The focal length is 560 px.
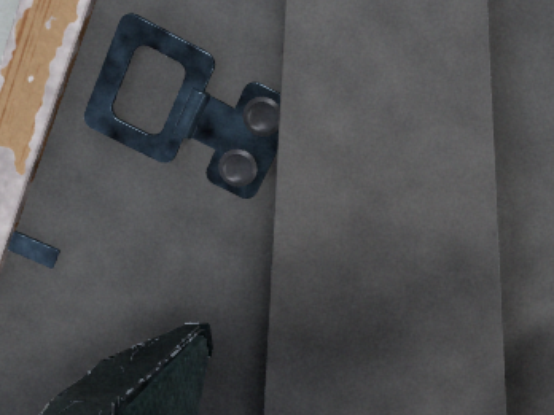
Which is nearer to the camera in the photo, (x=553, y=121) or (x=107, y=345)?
(x=553, y=121)

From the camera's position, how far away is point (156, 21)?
0.087 meters

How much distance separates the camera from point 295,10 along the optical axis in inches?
3.20

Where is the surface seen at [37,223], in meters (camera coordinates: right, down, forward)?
(-0.039, 0.003, 0.099)

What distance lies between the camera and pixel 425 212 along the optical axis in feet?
0.282

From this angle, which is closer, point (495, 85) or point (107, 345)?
point (495, 85)

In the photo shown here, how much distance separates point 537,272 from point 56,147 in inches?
3.22

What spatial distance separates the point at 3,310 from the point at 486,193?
0.085 metres

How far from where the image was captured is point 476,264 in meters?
0.087

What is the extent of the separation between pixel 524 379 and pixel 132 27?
0.089 metres

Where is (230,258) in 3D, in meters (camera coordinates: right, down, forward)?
(-0.008, 0.009, 0.097)

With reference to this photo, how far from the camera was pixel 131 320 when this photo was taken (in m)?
0.103

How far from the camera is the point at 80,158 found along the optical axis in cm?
9.5

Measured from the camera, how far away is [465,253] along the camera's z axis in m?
0.087

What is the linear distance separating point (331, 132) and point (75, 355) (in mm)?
62

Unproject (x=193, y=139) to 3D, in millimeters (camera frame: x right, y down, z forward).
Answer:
(-13, -11, 91)

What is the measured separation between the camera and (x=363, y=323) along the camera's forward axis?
0.092m

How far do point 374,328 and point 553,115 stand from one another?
0.147 feet

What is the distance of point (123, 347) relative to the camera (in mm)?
104

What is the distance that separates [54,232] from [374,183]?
0.054 meters
